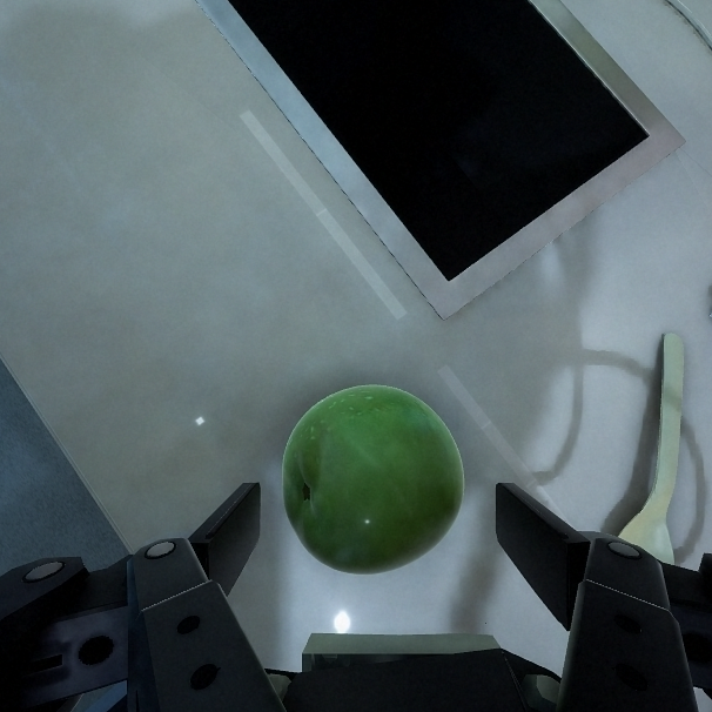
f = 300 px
Prompt: How far back from the lens is the pale spoon at 652,518? Reply in plain English.
Response: In camera coordinates, the pale spoon at 652,518 has a depth of 14.8cm.

Prompt: Looking at this photo, is the green apple at 367,501 or pixel 40,9 farther from where the picture was taken? Reply in plain English.
Response: Of the green apple at 367,501 and pixel 40,9, the one sitting further away is pixel 40,9.

Prompt: By how much does the camera's distance to pixel 356,119 exceed its distance to pixel 330,160? Reply in plain English.
Response: Relative to the camera, pixel 356,119 is deeper than pixel 330,160 by 28.9cm.

Prompt: Range to pixel 59,180? Reply in plain English.
Response: The depth at pixel 59,180 is 17.4cm.

Prompt: Which one is farther, camera-wise: pixel 264,24 or pixel 302,562? Reply in plain English.
Response: Of the pair pixel 264,24 and pixel 302,562, the one farther out is pixel 264,24.

Prompt: For the log: distance between the green apple at 367,501 and the pale spoon at 652,518? Reply in plain English.
Response: In the real scene, the green apple at 367,501 and the pale spoon at 652,518 are separated by 16.4cm, point to point.

Prompt: How far are pixel 264,24 and pixel 267,15 from each other? Reply in plain English.
Response: Straight-line distance, pixel 264,24 to pixel 267,15: 0.5cm.

Prompt: Give the depth of pixel 267,15 relative to the camera. Reply in plain English.
Response: Seen from the camera, pixel 267,15 lies at a depth of 24.1cm.

